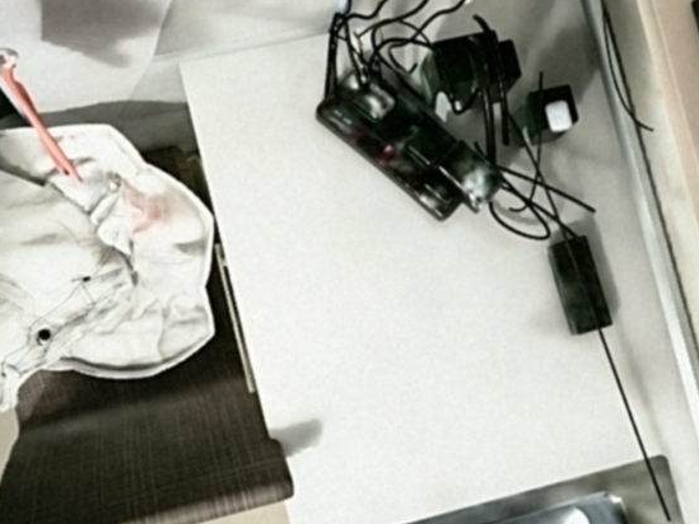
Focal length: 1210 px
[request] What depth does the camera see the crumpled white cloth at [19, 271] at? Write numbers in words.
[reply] one hundred seventy-three centimetres
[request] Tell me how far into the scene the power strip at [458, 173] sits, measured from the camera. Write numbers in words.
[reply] one hundred sixty centimetres
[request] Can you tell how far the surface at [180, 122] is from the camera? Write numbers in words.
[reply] one hundred ninety-eight centimetres
